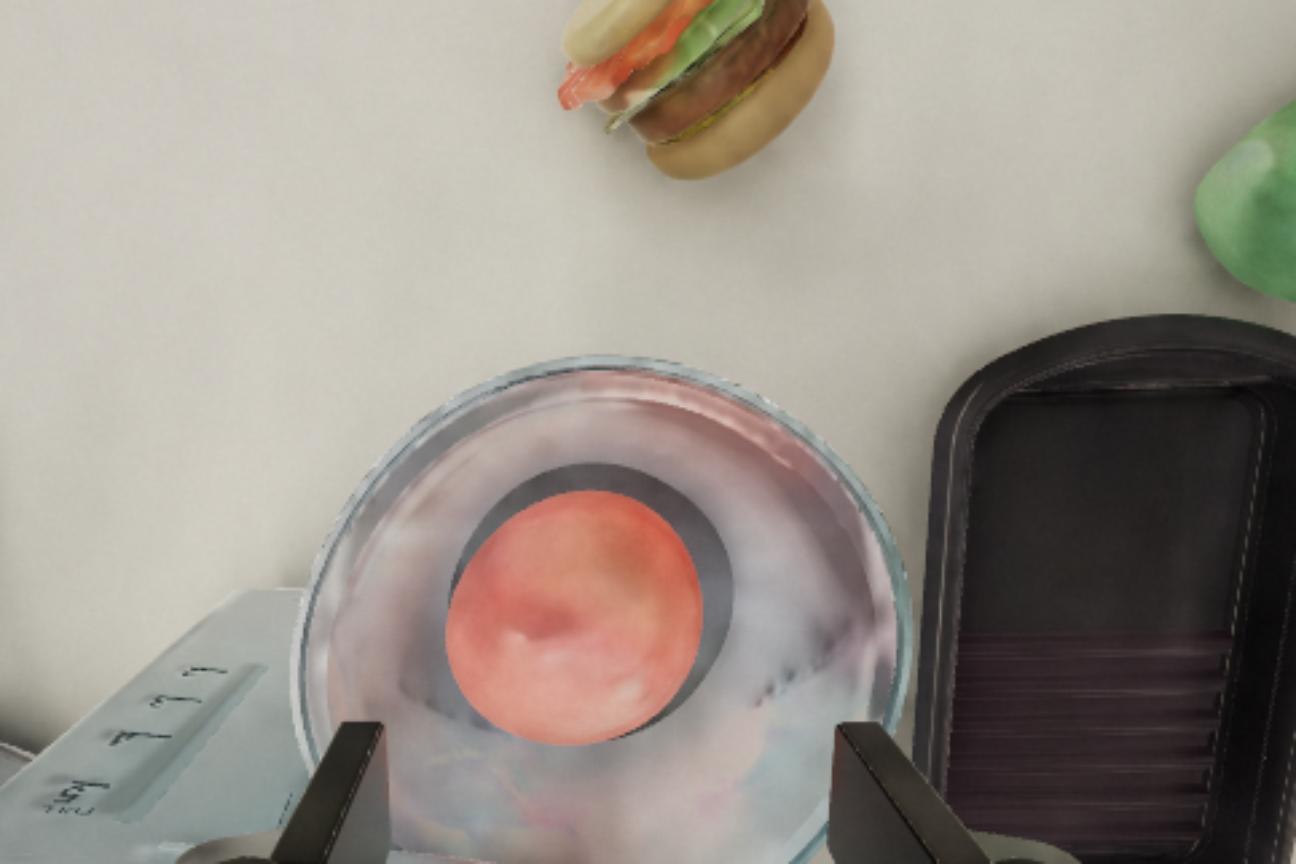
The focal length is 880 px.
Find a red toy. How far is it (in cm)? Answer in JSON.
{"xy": [583, 634], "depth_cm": 16.4}
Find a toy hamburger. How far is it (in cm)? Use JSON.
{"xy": [717, 92], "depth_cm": 25.8}
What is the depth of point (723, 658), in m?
0.21
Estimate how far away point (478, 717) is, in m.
0.21
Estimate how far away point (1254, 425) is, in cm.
34.0
